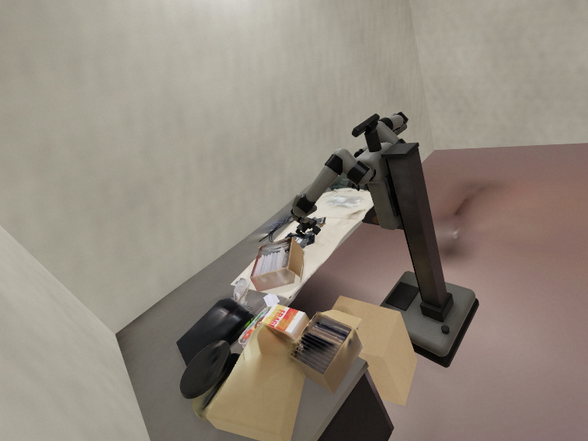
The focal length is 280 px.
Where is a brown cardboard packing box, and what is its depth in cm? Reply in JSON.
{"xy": [275, 279], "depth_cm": 145.5}
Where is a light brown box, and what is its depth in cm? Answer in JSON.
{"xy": [253, 398], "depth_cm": 89.2}
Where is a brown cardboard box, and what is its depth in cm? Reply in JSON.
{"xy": [327, 339], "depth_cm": 99.2}
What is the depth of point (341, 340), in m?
0.968
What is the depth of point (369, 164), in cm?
124.5
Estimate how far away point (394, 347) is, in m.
1.371
